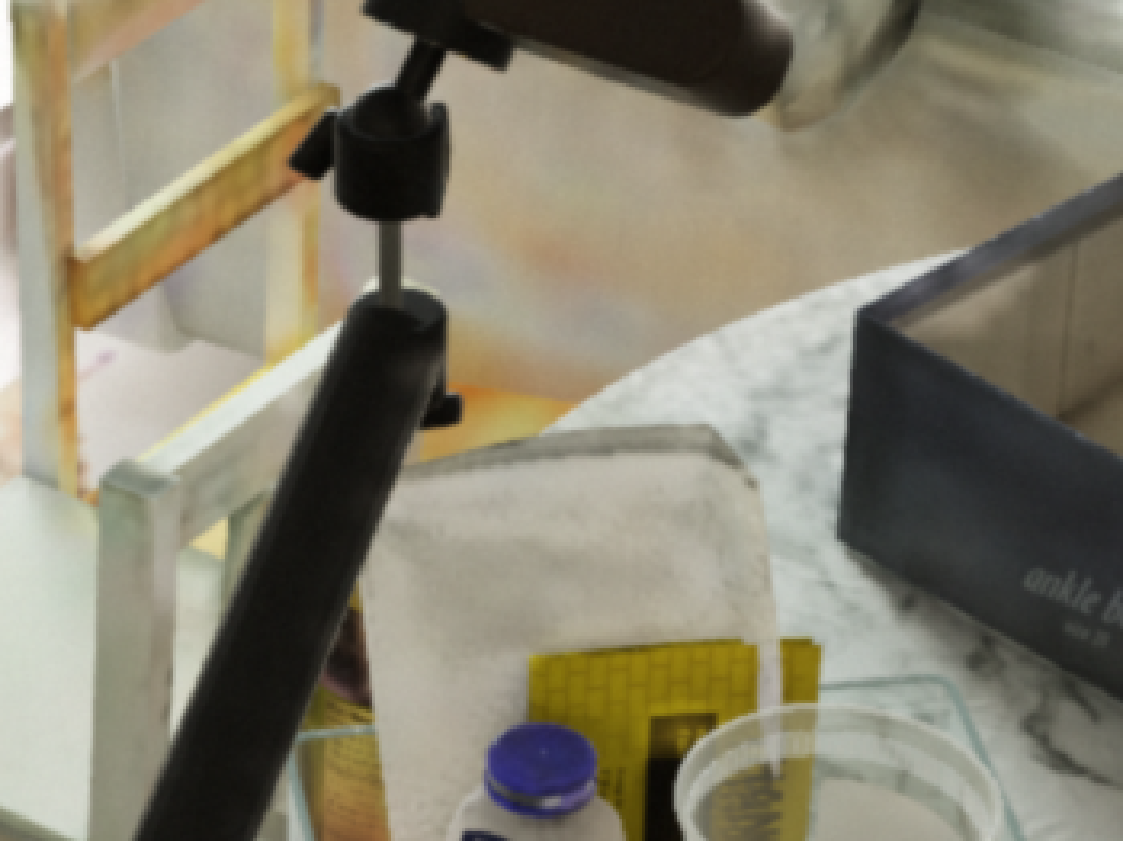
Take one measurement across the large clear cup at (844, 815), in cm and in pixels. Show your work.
Actual size ≈ 11.7 cm
Edge pixels: (683, 832), (1000, 799)
Size in pixels = √((1000 - 683)² + (832 - 799)²) = 319 px
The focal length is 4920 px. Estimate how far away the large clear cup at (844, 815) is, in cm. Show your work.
Depth = focal length · actual size / size in pixels = 4920 · 11.7 / 319 = 180.5 cm
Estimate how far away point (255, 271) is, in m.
3.426
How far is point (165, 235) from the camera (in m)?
2.962
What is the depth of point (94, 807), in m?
2.651
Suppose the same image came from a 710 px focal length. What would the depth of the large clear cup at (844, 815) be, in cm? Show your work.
Depth = focal length · actual size / size in pixels = 710 · 11.7 / 319 = 26.0 cm
